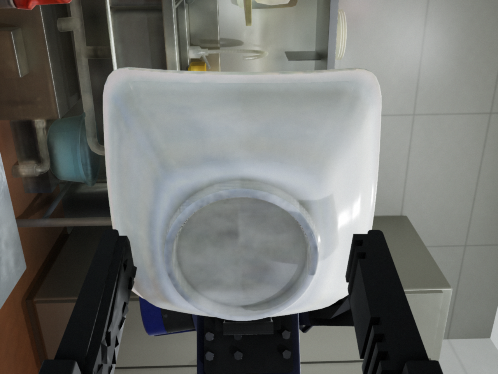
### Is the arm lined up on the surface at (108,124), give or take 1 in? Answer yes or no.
No.

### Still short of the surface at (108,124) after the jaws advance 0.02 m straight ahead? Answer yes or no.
Yes.

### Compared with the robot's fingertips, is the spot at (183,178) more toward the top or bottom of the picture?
The spot at (183,178) is nearer the top of the picture than the robot's fingertips.

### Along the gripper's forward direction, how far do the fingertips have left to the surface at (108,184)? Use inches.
Depth-wise, along the approach, the surface at (108,184) lies in front of the fingers by 1.2 in.

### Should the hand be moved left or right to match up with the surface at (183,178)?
The side of the gripper that the surface at (183,178) is on is the left.

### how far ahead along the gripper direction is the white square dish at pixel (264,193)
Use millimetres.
The white square dish at pixel (264,193) lies ahead of the gripper tips, along the gripper axis, by 5 mm.

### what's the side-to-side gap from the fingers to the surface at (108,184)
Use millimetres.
Lining my fingers up with the surface at (108,184) takes a sideways move of 41 mm left.

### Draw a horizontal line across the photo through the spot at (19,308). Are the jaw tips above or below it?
In the photo, the jaw tips are above the spot at (19,308).

